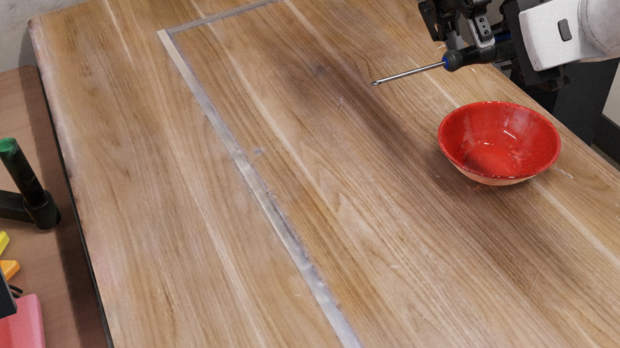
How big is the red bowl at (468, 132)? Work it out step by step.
Actual size: about 16.4 cm
Edges: (438, 143), (561, 143)
Size in the image = 561 - 438 = 123 px
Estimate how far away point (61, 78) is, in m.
1.288
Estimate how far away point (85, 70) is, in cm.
129.6
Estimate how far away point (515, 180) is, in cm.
89.8
